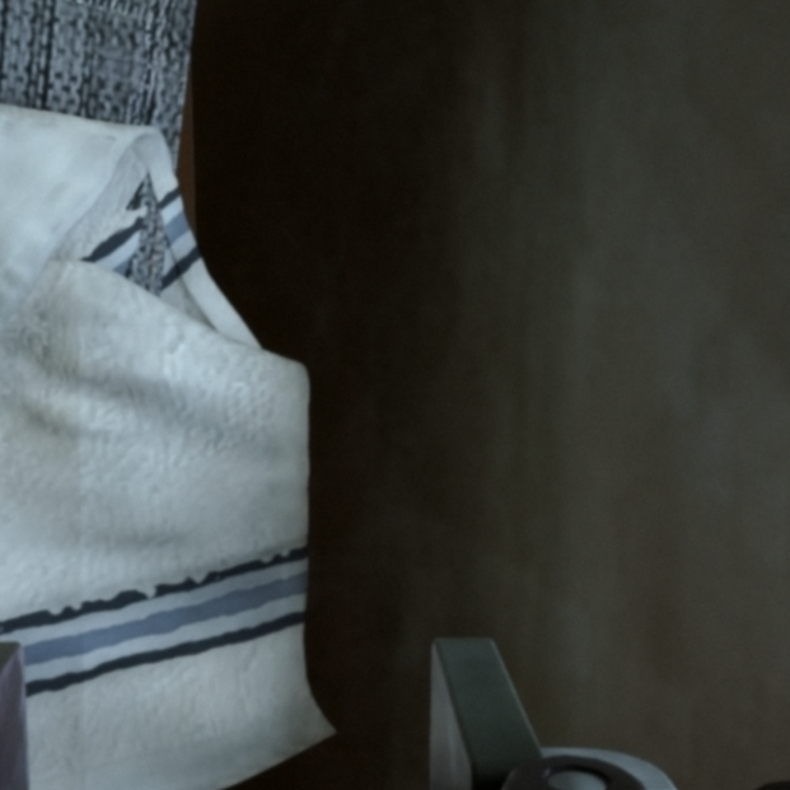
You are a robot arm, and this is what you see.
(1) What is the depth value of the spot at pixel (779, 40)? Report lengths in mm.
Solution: 183 mm
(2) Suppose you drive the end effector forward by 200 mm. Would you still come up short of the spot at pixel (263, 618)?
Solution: No
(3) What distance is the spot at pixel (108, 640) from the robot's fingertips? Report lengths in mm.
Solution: 95 mm
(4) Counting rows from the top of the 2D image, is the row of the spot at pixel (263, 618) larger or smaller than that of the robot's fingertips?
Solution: Smaller
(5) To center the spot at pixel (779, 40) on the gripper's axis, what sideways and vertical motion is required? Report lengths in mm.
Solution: Right: 86 mm, then up: 92 mm
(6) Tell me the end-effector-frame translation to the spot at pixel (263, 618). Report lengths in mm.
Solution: Right: 1 mm, then down: 20 mm, then forward: 100 mm
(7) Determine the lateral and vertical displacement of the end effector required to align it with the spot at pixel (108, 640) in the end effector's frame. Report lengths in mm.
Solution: Left: 31 mm, then down: 21 mm
